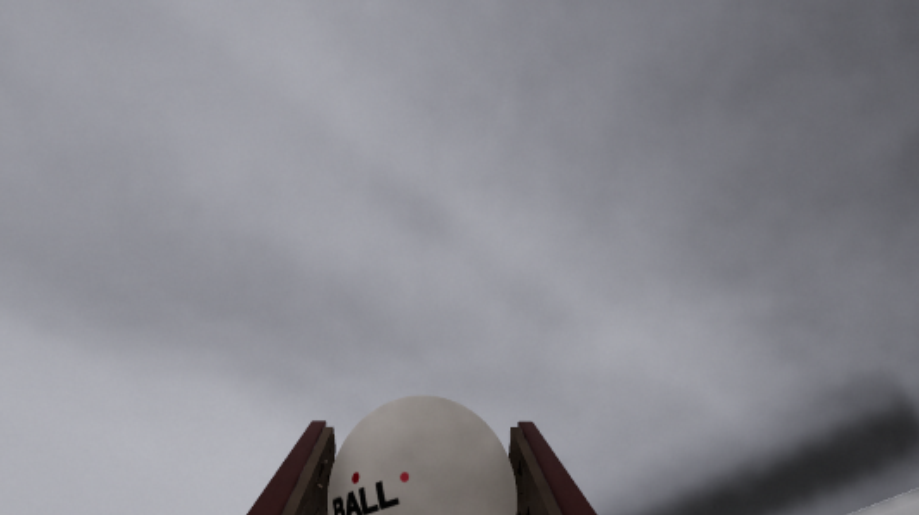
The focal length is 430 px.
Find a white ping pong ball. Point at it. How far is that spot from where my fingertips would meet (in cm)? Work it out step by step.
Where the fingertips would meet: pixel (422, 470), depth ≈ 10.2 cm
White ping pong ball: pixel (418, 491), depth ≈ 7.6 cm
Forward = object depth - fingertip depth = 7.6 - 10.2 = -2.6 cm
Right of the fingertips ≈ -0.1 cm
Down from the fingertips ≈ -0.8 cm
Straight-line distance = √(forward² + right² + down²) = √((-2.6)² + (-0.1)² + (-0.8)²) = 2.7 cm
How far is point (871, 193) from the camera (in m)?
0.139
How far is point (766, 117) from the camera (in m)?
0.127
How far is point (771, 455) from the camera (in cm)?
20.2
